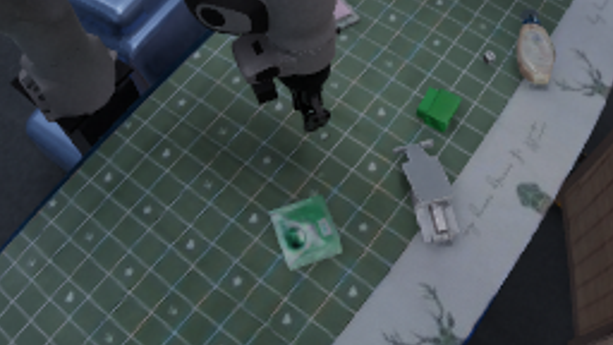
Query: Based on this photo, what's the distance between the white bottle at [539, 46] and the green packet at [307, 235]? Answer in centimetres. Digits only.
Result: 55.1
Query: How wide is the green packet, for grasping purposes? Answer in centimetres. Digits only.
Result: 9.2
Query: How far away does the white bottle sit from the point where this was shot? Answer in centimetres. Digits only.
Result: 92.8
